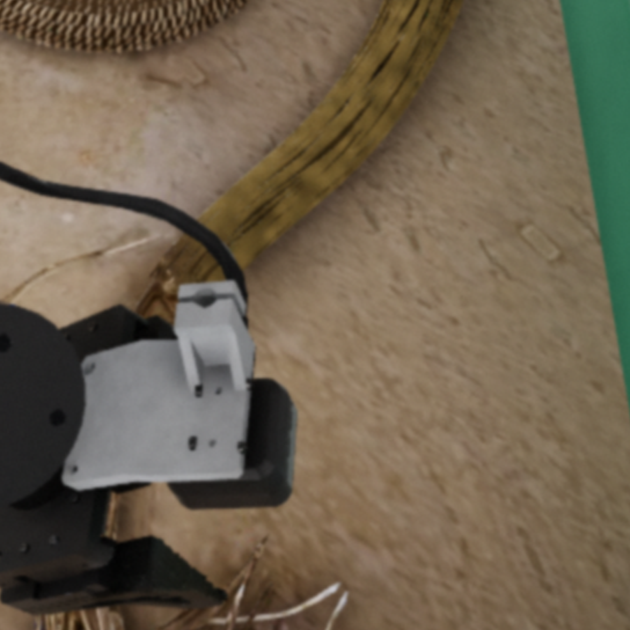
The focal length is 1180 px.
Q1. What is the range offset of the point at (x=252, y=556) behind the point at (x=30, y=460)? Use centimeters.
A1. About 25.9 cm.

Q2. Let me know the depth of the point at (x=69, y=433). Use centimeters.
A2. About 33.0 cm.

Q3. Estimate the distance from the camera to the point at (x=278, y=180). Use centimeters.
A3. About 67.6 cm.

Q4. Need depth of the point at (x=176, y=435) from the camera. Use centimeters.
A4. About 39.0 cm.

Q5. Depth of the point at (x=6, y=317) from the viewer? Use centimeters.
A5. About 31.1 cm.

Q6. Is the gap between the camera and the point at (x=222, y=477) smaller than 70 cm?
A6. Yes.

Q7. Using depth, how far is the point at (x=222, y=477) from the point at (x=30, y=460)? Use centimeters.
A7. About 7.8 cm.

